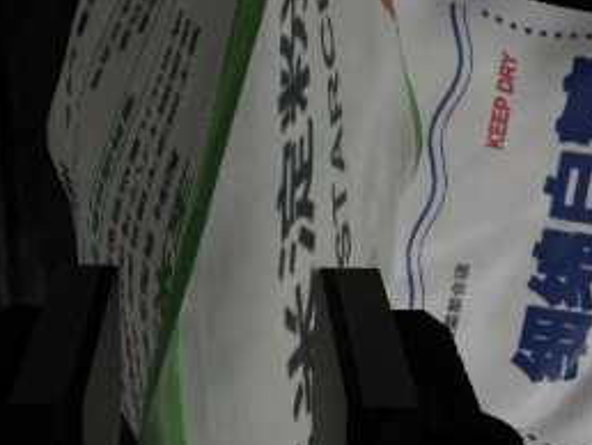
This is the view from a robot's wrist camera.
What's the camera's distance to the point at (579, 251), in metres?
Depth: 0.362 m.
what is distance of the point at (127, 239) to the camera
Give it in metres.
That's 0.183 m.
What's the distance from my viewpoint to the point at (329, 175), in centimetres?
Maybe 19.6 cm.
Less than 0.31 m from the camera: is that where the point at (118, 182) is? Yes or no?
yes
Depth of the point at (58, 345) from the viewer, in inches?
I'd estimate 5.2 in.
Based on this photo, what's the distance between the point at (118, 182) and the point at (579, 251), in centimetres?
My estimate is 19.9 cm.
